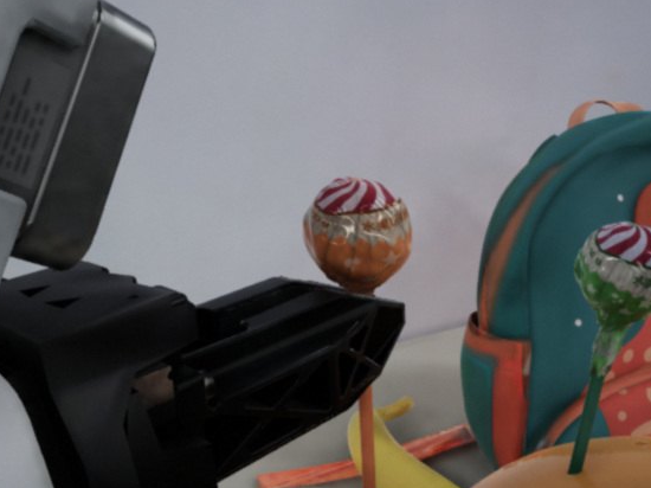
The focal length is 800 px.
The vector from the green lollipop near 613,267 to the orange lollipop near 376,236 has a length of 72 millimetres.
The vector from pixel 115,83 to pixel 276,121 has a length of 615 millimetres.
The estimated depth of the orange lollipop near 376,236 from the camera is 184 millimetres.
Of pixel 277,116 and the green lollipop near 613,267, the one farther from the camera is pixel 277,116.
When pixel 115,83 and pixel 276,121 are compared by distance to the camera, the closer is pixel 115,83.
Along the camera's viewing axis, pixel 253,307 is 183 millimetres out.
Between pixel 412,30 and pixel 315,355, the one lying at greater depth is pixel 412,30.
